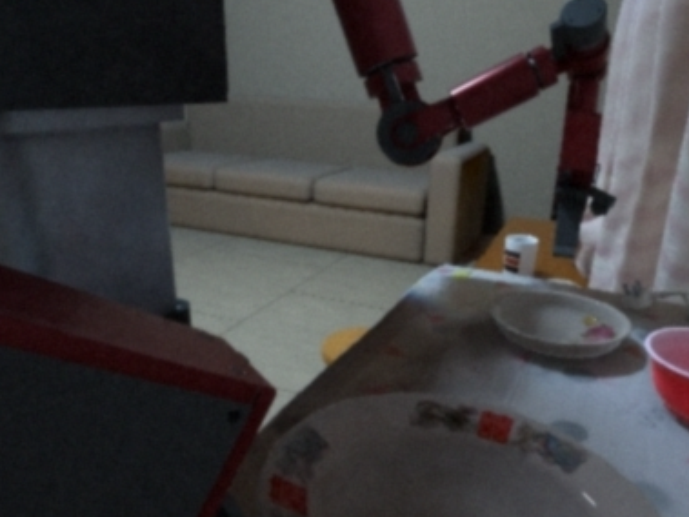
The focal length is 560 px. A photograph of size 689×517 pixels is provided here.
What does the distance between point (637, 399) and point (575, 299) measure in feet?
0.629

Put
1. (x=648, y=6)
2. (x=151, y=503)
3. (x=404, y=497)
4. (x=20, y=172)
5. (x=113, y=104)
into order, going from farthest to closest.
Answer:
(x=648, y=6) > (x=113, y=104) > (x=20, y=172) > (x=404, y=497) > (x=151, y=503)

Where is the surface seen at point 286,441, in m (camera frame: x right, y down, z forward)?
(-0.031, 0.099, 0.300)

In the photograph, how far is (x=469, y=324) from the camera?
2.152 ft

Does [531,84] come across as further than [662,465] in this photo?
Yes

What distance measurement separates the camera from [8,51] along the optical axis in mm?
368

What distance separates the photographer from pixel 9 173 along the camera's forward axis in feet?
1.330

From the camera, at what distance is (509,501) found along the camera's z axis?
31.4 cm

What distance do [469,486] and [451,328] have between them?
1.081 feet

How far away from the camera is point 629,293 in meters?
0.708

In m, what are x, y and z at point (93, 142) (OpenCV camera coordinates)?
(-0.194, -0.089, 0.450)

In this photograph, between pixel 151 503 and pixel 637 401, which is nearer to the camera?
pixel 151 503

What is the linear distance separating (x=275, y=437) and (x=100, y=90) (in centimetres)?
29.6

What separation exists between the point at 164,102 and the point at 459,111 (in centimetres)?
44.3

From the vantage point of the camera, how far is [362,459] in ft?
1.062

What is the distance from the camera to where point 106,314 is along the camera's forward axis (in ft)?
0.515

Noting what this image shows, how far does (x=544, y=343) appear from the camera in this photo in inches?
22.07

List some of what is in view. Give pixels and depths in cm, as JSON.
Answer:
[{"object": "white power cord", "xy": [644, 299], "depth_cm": 68.4}, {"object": "white rose pattern plate", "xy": [524, 308], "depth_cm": 68.1}]
